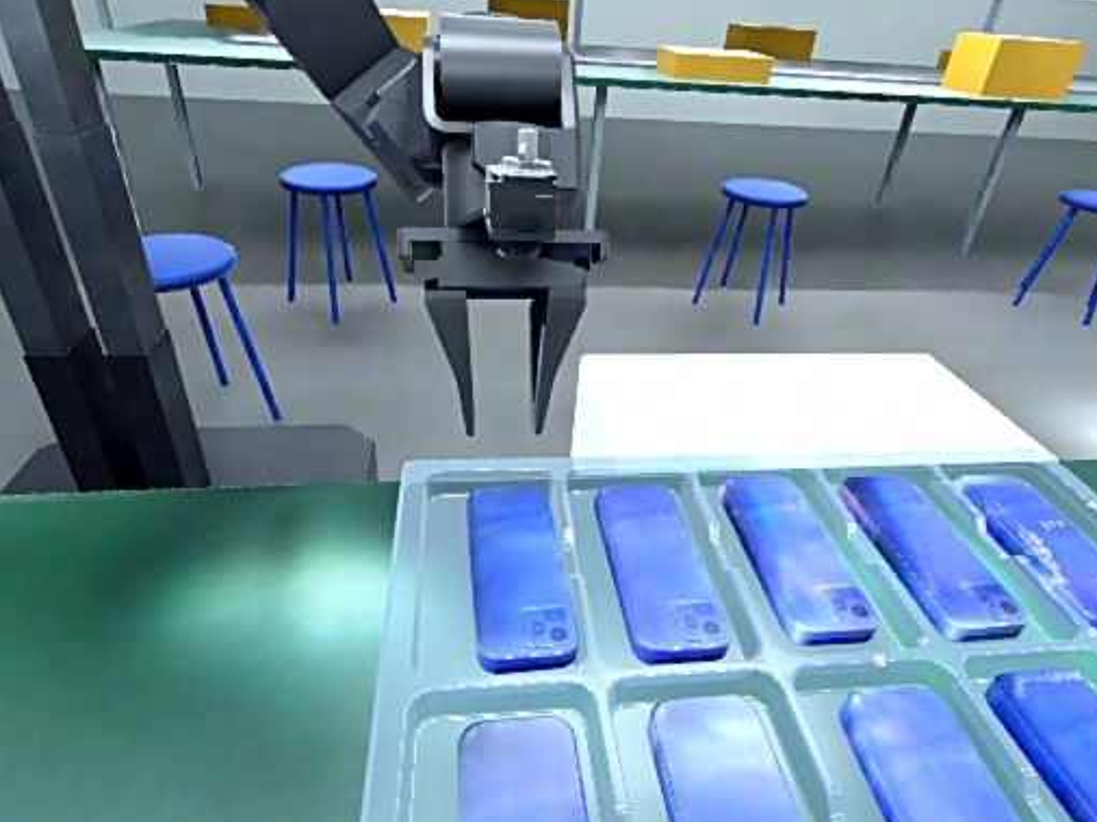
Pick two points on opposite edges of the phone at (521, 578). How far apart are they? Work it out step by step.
Real span: about 5.2 cm
Edges: (470, 582), (565, 576)
Span in pixels = sqrt((565 - 470)^2 + (582 - 576)^2) = 95 px
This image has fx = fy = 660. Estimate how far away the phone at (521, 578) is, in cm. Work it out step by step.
Depth = focal length * real span / span in pixels = 660 * 5.2 / 95 = 36.1 cm
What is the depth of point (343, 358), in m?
2.045
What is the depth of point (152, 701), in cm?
30.7
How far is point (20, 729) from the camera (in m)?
0.292
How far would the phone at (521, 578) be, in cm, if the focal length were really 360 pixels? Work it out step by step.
Depth = focal length * real span / span in pixels = 360 * 5.2 / 95 = 19.7 cm
